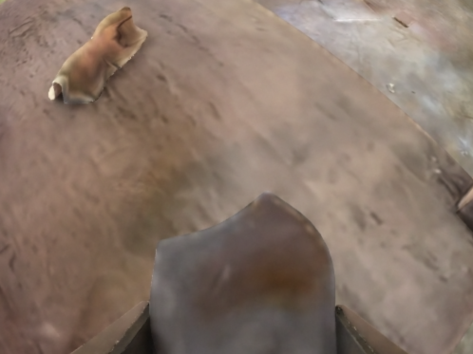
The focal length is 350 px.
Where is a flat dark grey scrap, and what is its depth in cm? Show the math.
Position in the image: (278, 318)
Edges: (150, 327), (335, 314)
Size in the image = √((335 - 150)² + (327 - 314)²) = 185 px
True size ≈ 4.7 cm
Depth = focal length × true size / size in the image = 350 × 4.7 / 185 = 8.9 cm
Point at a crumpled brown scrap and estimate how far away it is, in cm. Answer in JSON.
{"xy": [88, 65], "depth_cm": 17.6}
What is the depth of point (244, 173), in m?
0.16
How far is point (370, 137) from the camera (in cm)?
17.7
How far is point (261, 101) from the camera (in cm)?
18.2
